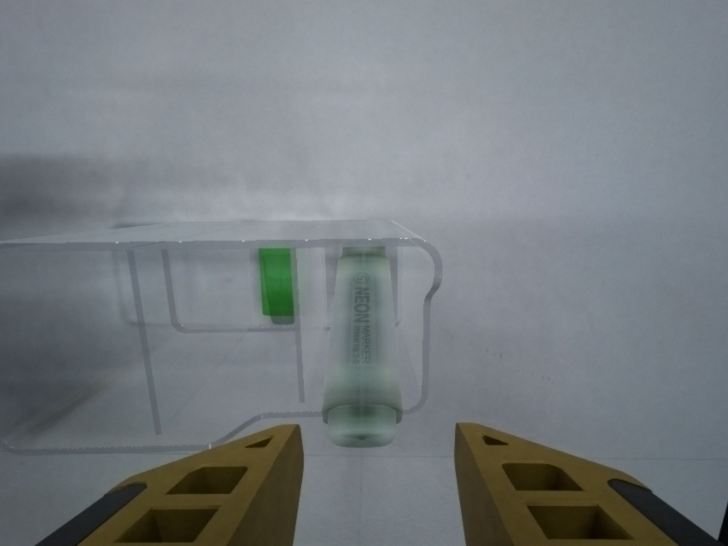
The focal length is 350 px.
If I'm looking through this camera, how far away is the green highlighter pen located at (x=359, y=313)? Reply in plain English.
The green highlighter pen located at (x=359, y=313) lies at roughly 13.2 cm from the camera.
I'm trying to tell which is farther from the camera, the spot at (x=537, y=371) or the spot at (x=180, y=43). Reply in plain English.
From the camera's viewpoint, the farther of the spot at (x=537, y=371) and the spot at (x=180, y=43) is the spot at (x=537, y=371).
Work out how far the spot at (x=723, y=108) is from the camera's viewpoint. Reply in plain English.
In camera coordinates, the spot at (x=723, y=108) has a depth of 17.7 cm.
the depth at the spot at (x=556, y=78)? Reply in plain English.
The range from the camera to the spot at (x=556, y=78) is 17.4 cm.
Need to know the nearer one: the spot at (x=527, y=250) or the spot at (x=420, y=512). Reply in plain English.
Of the spot at (x=527, y=250) and the spot at (x=420, y=512), nearest the camera position is the spot at (x=527, y=250).
